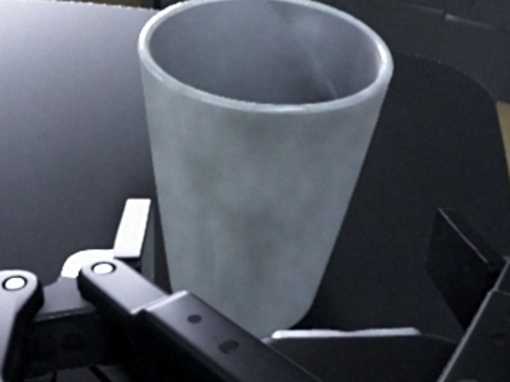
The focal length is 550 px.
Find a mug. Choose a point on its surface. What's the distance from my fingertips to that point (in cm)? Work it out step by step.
Where the fingertips would meet: at (289, 214), depth ≈ 17.4 cm
Mug: at (255, 218), depth ≈ 17.7 cm
Ahead = object depth - fingertip depth = 17.7 - 17.4 = 0.3 cm
Right of the fingertips ≈ -1.0 cm
Down from the fingertips ≈ 0.1 cm
Distance = √(ahead² + right² + down²) = √(0.3² + (-1.0)² + 0.1²) = 1.0 cm
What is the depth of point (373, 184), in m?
0.31
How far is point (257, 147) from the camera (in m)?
0.15
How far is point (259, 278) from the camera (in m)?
0.20
